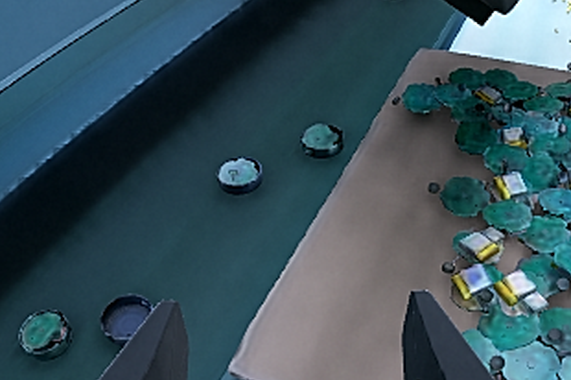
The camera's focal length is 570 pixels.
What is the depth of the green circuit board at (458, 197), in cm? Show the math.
True size ≈ 2.6 cm
Edges: (440, 197), (489, 197)
Size in pixels = 489 − 440 = 49 px
Depth = focal length × true size ÷ size in pixels = 570 × 2.6 ÷ 49 = 30.2 cm
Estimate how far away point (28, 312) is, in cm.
29.3
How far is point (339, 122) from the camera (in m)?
0.424
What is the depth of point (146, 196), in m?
0.372
